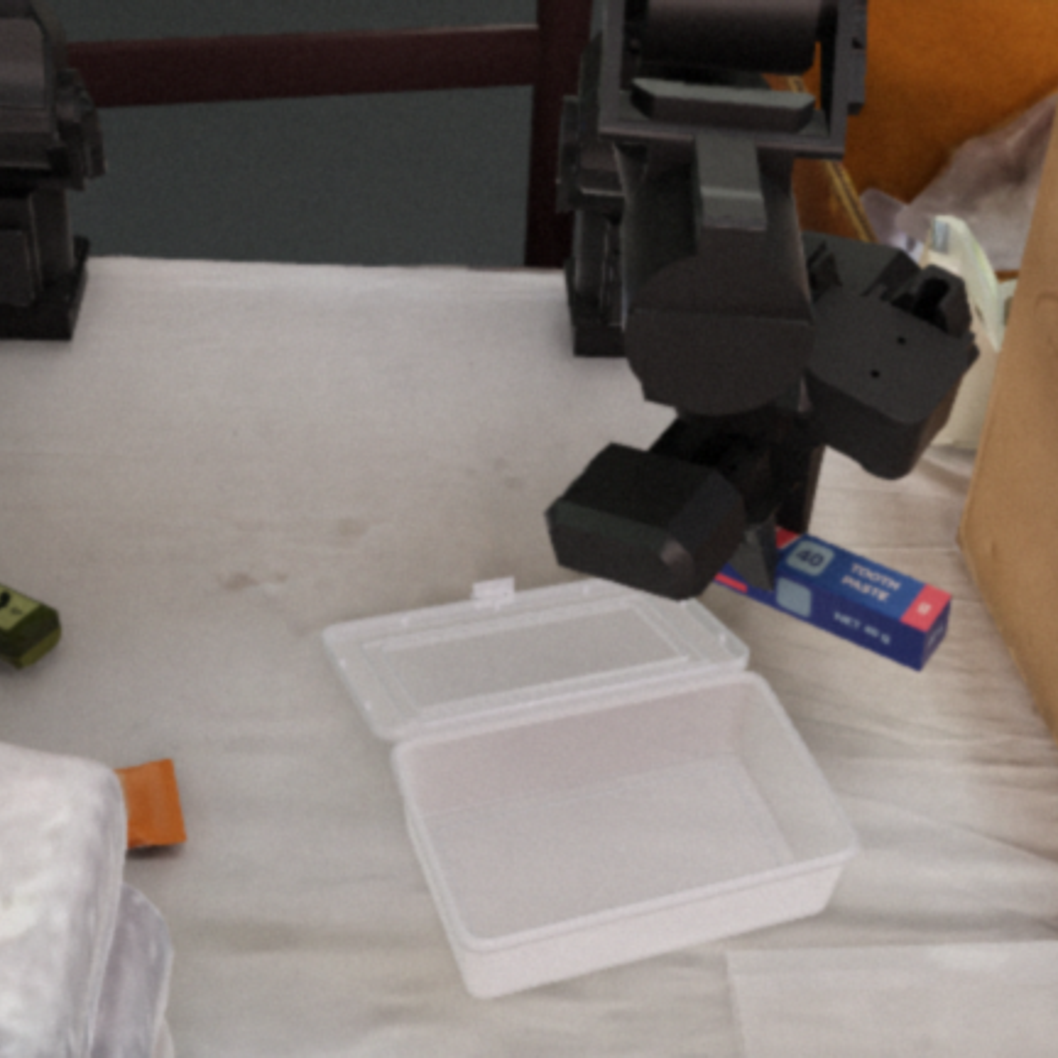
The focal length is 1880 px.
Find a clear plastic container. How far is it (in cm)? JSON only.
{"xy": [593, 775], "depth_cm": 75.6}
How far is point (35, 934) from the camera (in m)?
0.48
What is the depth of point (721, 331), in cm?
55.6
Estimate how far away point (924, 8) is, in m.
1.45
